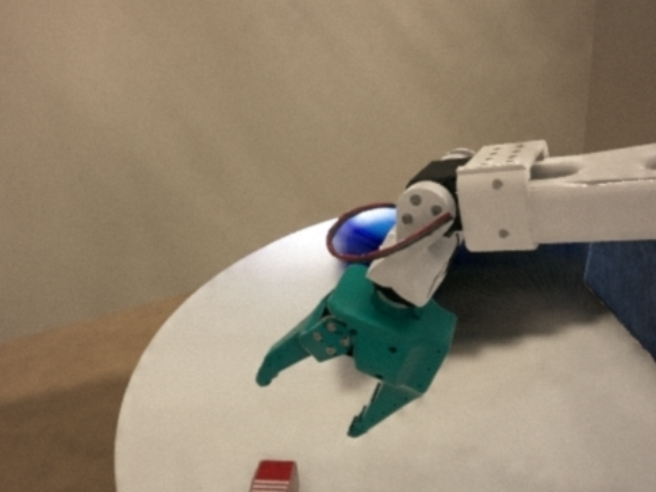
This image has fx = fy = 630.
distance camera pixel (91, 456) 153.2cm
Tell me the distance between the camera and pixel (103, 215). 207.4cm
Which is further off, pixel (426, 475) or pixel (334, 339)? pixel (426, 475)
Tell me if pixel (141, 226) is farther away than pixel (478, 323). yes
For this image, determine the depth of pixel (598, 377). 46.1cm
Next, the distance between pixel (91, 456) and pixel (478, 323). 128.5cm
Quick check: how far is pixel (103, 215) from pixel (598, 377)? 187.2cm
